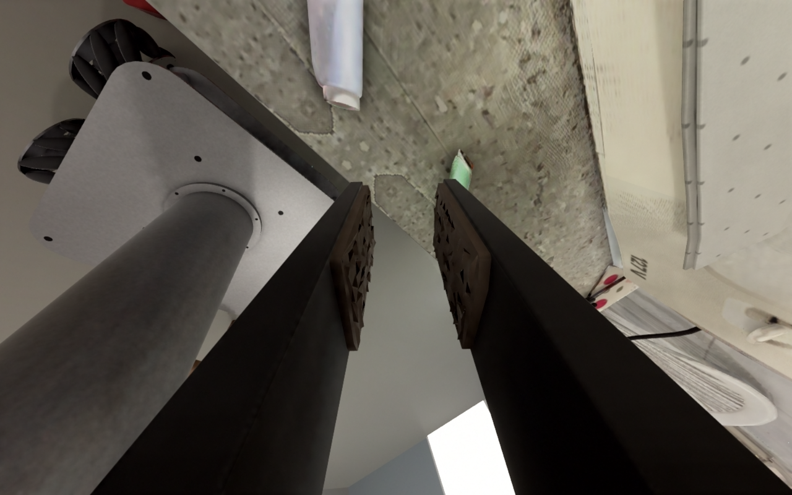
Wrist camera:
up/down move to align with the white thread spool at (346,31) (tool frame) (meters) = 0.061 up
side offset from the jaws to the white thread spool at (346,31) (meters) = 0.023 left
TCP lateral offset to pixel (333,39) (meters) = 0.028 left
TCP centering move for pixel (750,60) (meters) = 0.110 right / 0.047 up
pixel (721,70) sideways correction (meters) = 0.102 right
gripper advance to level with the white thread spool at (346,31) (meters) = 0.051
fingertip plane to pixel (333,39) (meters) = 0.049
